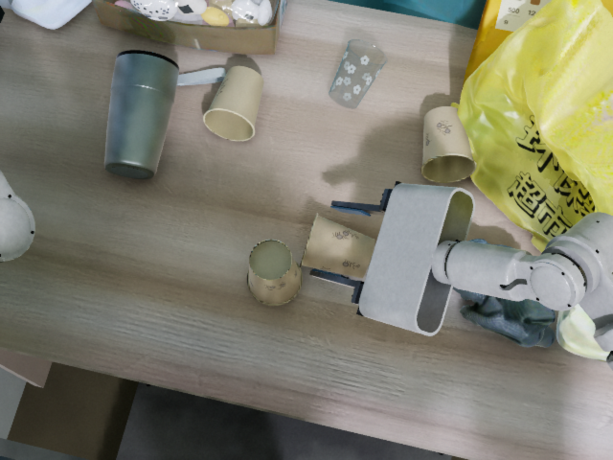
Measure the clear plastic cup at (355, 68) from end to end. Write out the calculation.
Physical size ~ 9.4 cm
Endpoints: (334, 101), (372, 44)
Apparent size = sqrt((372 - 334)**2 + (101 - 44)**2) = 69 px
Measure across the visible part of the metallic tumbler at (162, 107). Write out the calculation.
Physical size ~ 16.5 cm
Endpoints: (148, 179), (172, 59)
Apparent size = sqrt((172 - 148)**2 + (179 - 59)**2) = 122 px
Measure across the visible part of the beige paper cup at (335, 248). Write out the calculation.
Physical size ~ 8.2 cm
Endpoints: (307, 239), (369, 259)
Apparent size = sqrt((369 - 307)**2 + (259 - 239)**2) = 65 px
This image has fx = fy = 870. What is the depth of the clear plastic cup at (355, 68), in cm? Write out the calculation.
Distance from the camera = focal length * physical size / apparent size = 870 * 9.4 / 69 = 118.5 cm
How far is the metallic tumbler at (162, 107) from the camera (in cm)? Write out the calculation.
Distance from the camera = focal length * physical size / apparent size = 870 * 16.5 / 122 = 117.7 cm
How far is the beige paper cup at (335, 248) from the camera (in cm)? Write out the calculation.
Distance from the camera = focal length * physical size / apparent size = 870 * 8.2 / 65 = 109.8 cm
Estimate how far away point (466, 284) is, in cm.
89.4
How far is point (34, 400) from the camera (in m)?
1.839
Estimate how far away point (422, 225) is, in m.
0.947
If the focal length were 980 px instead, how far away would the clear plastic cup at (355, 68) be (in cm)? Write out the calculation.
Distance from the camera = focal length * physical size / apparent size = 980 * 9.4 / 69 = 133.5 cm
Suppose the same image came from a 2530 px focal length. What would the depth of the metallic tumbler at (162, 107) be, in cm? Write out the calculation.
Distance from the camera = focal length * physical size / apparent size = 2530 * 16.5 / 122 = 342.2 cm
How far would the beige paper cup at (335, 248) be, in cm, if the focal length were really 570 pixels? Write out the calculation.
Distance from the camera = focal length * physical size / apparent size = 570 * 8.2 / 65 = 71.9 cm
